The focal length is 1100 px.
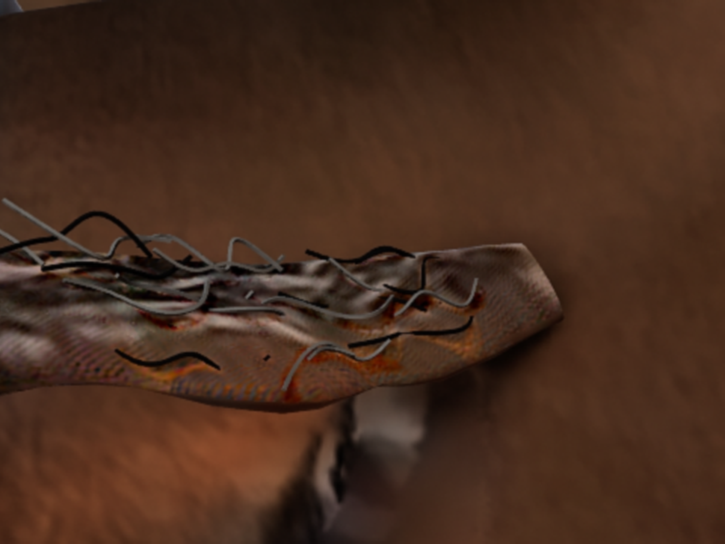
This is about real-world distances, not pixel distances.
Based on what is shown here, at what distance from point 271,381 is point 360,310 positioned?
2.63 inches

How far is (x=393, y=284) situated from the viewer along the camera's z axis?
0.509 metres

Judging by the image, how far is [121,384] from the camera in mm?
416

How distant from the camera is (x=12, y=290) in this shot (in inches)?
16.07

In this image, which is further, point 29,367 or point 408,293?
point 408,293

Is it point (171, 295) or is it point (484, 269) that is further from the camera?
point (484, 269)

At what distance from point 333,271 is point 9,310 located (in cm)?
15.4

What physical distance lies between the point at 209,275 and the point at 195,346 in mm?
46

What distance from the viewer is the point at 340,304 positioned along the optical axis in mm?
493

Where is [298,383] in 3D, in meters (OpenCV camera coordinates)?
(-0.026, 0.046, 0.453)

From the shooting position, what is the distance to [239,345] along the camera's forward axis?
44.5 cm

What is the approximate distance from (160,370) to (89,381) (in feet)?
0.091

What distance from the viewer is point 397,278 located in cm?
51.2

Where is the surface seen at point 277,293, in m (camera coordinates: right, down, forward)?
(-0.037, 0.010, 0.481)

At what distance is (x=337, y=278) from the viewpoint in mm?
502

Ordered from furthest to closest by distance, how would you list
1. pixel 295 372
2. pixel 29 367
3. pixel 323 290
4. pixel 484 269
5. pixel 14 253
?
pixel 484 269, pixel 323 290, pixel 295 372, pixel 14 253, pixel 29 367

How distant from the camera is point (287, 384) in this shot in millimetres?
446

